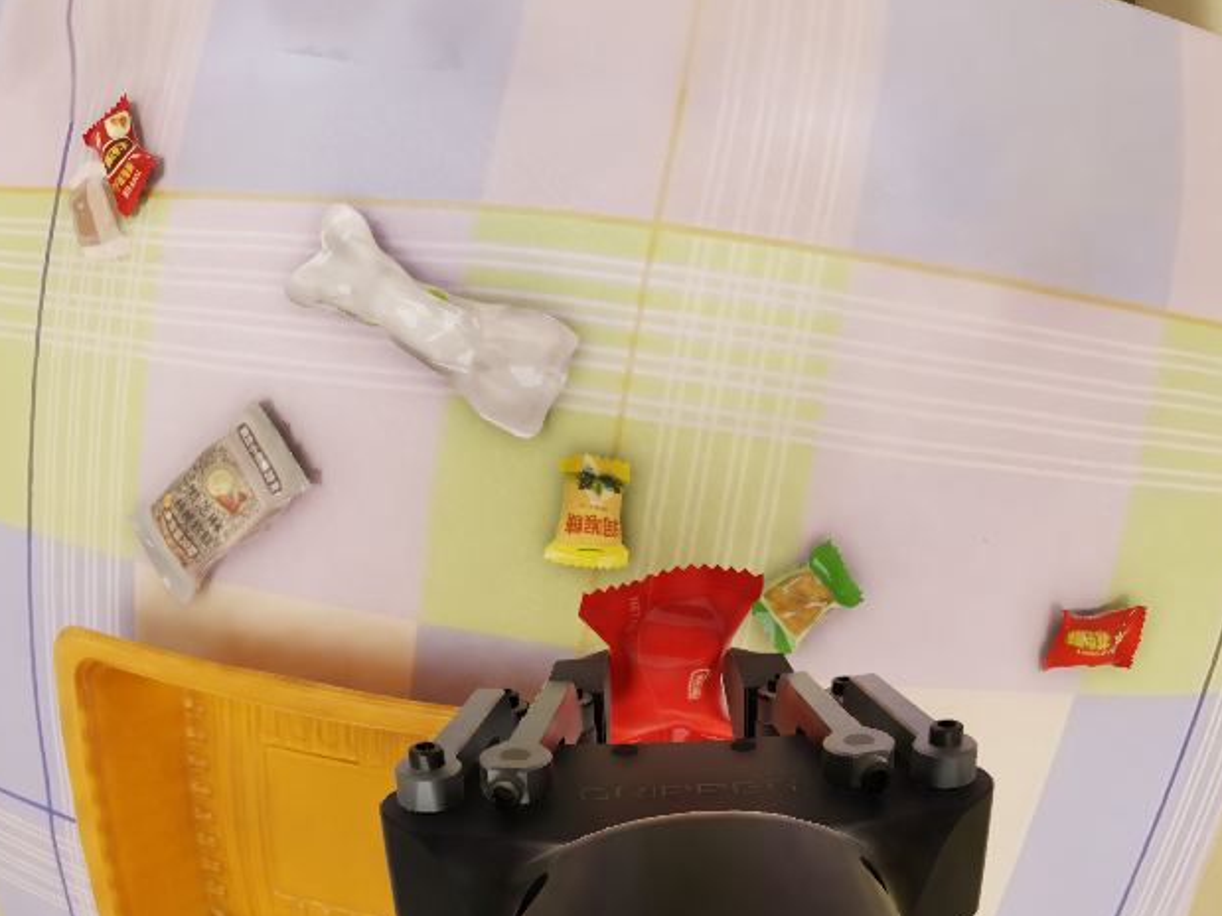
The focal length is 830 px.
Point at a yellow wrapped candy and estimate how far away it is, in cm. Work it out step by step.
Location: (591, 502)
Edge pixels: (586, 568), (588, 456)
Span in the image = sqrt((588 - 586)^2 + (568 - 456)^2) = 112 px
Actual span ≈ 4.3 cm
Distance = focal length * actual span / span in the image = 830 * 4.3 / 112 = 31.9 cm
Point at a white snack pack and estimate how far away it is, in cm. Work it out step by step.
Location: (530, 348)
Edge pixels: (314, 256), (560, 391)
Span in the image = sqrt((560 - 314)^2 + (391 - 256)^2) = 281 px
Actual span ≈ 10.7 cm
Distance = focal length * actual span / span in the image = 830 * 10.7 / 281 = 31.6 cm
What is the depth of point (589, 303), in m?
0.309
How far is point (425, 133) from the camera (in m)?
0.307
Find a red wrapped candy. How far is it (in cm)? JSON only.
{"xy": [125, 156], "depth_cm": 29.6}
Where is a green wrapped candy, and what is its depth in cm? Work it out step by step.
Location: (786, 620)
Edge pixels: (764, 627), (848, 569)
Span in the image = sqrt((848 - 764)^2 + (627 - 569)^2) = 102 px
Actual span ≈ 3.9 cm
Distance = focal length * actual span / span in the image = 830 * 3.9 / 102 = 31.7 cm
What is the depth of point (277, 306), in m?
0.313
